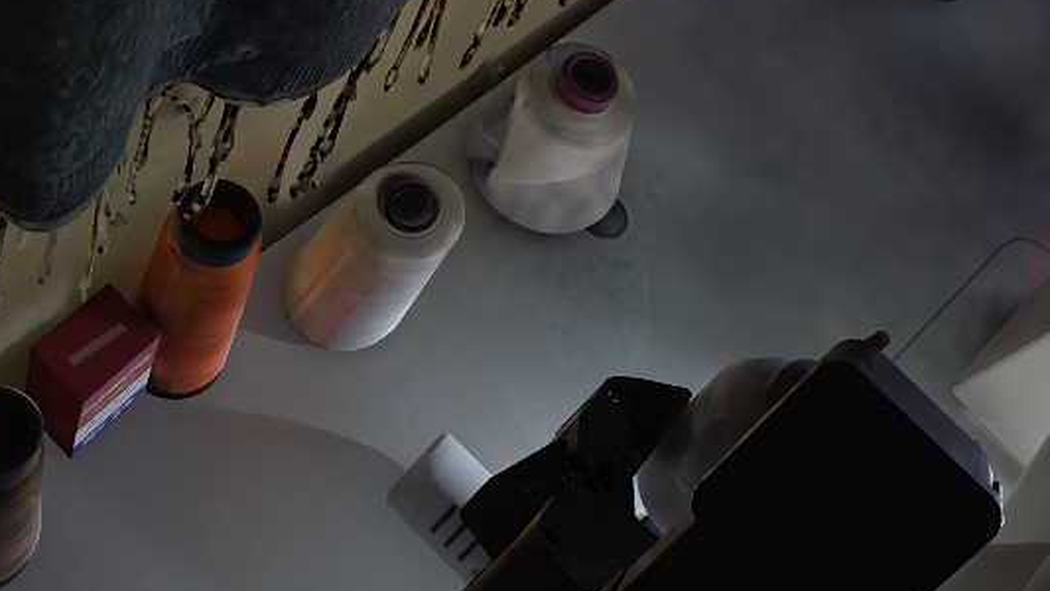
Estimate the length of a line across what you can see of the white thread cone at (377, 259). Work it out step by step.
True span ~ 5.1 cm
Edge pixels: (331, 217), (417, 295)
Span in the image = sqrt((417 - 331)**2 + (295 - 217)**2) = 116 px
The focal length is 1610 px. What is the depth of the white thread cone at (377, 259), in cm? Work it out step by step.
Depth = focal length * true span / span in the image = 1610 * 5.1 / 116 = 70.8 cm
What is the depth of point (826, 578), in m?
0.328
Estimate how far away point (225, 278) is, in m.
0.605
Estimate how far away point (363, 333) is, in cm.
70.5
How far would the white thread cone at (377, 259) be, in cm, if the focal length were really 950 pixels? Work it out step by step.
Depth = focal length * true span / span in the image = 950 * 5.1 / 116 = 41.8 cm
